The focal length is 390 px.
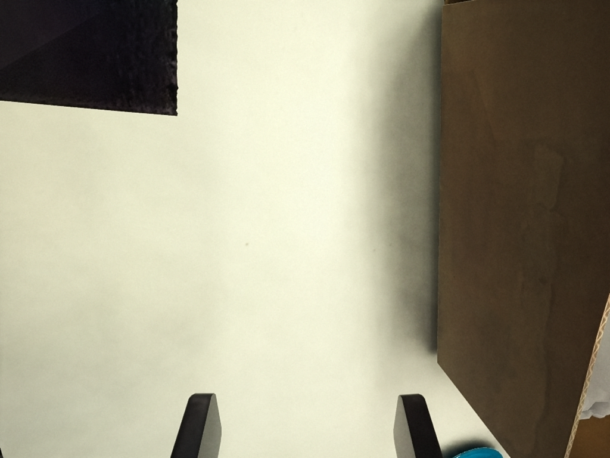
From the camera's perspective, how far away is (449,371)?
0.267m

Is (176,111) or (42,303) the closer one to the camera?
(176,111)

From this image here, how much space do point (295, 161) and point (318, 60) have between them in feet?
0.166

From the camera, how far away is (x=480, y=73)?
168 mm

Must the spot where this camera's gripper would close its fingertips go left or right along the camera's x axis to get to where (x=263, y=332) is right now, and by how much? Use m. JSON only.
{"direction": "left", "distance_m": 0.026}

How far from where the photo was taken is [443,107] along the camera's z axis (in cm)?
19.9

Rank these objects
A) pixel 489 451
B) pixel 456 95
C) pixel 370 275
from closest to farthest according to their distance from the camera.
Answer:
1. pixel 456 95
2. pixel 370 275
3. pixel 489 451

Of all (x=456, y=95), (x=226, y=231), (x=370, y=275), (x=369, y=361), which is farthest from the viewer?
(x=369, y=361)

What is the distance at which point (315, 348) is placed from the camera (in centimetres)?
26.1

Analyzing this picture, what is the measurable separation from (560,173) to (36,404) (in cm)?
28.9

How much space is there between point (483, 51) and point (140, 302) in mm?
209

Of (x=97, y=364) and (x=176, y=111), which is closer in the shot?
(x=176, y=111)

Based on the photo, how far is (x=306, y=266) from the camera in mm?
233

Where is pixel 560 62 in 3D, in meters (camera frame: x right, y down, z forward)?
(0.086, -0.056, 0.130)

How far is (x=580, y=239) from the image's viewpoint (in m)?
0.139

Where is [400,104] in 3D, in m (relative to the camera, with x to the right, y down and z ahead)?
(0.051, -0.066, 0.207)

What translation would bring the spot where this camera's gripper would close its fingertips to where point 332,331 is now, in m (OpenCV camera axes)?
(0.018, 0.015, 0.140)

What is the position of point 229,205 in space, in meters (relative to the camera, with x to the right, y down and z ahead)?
(-0.040, -0.012, 0.206)

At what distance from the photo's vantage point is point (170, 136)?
0.608 ft

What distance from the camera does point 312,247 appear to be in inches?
9.01

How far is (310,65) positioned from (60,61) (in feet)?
0.356

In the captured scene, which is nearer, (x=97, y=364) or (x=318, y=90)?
(x=318, y=90)

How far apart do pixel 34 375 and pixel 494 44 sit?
0.927 ft

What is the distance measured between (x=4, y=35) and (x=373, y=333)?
251 mm

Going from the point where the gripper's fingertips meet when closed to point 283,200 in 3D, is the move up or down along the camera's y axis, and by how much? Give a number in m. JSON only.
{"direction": "up", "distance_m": 0.069}

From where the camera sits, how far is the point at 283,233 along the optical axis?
22.1 cm

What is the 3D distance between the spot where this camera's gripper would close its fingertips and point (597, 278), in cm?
10.9
